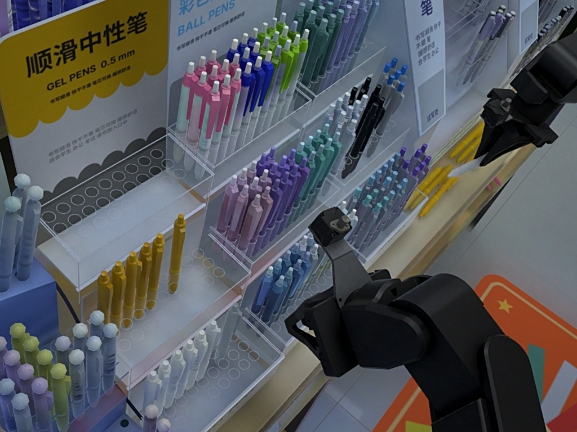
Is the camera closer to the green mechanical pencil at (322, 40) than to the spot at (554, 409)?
Yes
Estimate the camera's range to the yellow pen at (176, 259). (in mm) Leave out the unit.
694
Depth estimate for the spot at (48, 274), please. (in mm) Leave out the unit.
613
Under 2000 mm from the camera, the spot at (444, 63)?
Yes
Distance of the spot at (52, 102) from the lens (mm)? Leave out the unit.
555
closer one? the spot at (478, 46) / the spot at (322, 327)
spot at (322, 327)
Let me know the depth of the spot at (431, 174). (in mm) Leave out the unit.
1110
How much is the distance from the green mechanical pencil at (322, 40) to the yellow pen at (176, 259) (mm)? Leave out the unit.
295
